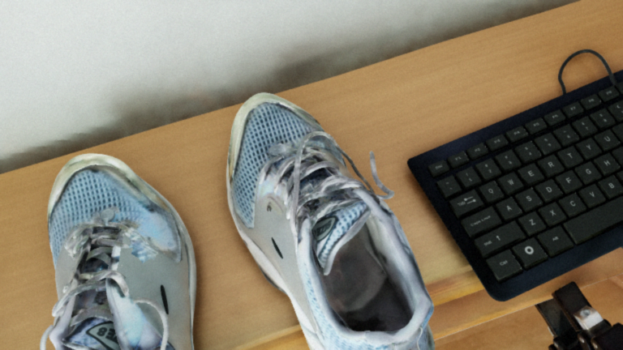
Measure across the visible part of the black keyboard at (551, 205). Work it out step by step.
Real size ≈ 14.1 cm
Edge pixels: (514, 115), (577, 267)
Size in pixels = √((577 − 514)² + (267 − 115)²) = 165 px
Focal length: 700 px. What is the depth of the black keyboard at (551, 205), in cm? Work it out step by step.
Depth = focal length × real size ÷ size in pixels = 700 × 14.1 ÷ 165 = 59.8 cm
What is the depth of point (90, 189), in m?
0.542
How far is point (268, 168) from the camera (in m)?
0.543
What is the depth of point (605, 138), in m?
0.599
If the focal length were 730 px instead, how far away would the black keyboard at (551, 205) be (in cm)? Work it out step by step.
Depth = focal length × real size ÷ size in pixels = 730 × 14.1 ÷ 165 = 62.4 cm
